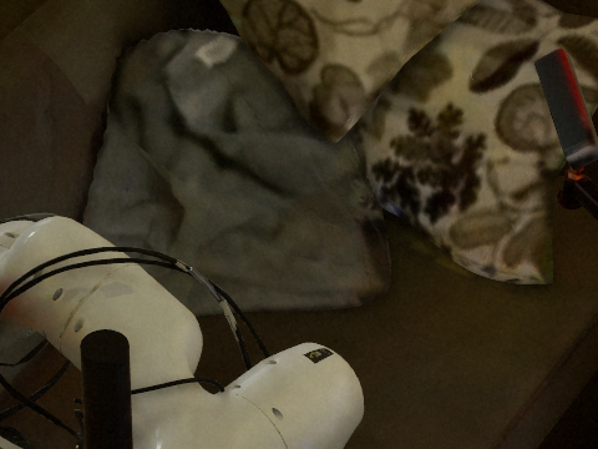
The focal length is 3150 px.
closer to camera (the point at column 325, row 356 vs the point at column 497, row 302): the point at column 325, row 356
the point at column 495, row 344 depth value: 13.1 ft
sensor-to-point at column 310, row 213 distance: 13.5 ft
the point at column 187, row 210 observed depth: 13.4 ft
